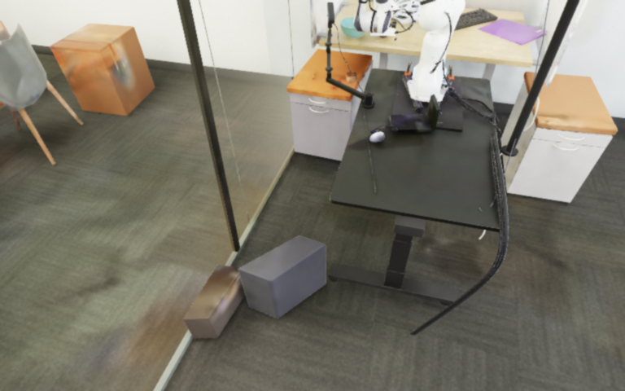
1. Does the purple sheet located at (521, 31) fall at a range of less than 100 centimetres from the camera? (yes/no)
no
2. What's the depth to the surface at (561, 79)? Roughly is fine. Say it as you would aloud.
two hundred twenty centimetres
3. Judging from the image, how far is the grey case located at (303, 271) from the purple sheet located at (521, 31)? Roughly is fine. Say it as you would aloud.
one hundred eighty-five centimetres
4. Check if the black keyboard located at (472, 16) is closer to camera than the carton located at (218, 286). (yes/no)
no
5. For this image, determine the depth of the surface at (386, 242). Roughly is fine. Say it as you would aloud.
two hundred six centimetres
